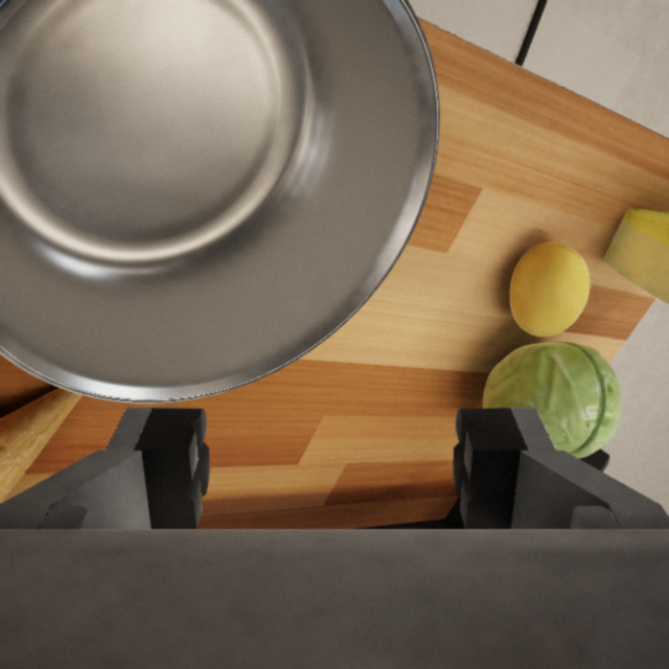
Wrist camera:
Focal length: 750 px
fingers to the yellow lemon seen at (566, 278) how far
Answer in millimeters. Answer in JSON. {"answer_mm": 199}
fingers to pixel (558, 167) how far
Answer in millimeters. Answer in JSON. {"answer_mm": 210}
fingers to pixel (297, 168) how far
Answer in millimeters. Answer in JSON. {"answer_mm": 120}
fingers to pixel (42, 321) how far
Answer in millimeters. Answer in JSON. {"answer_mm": 94}
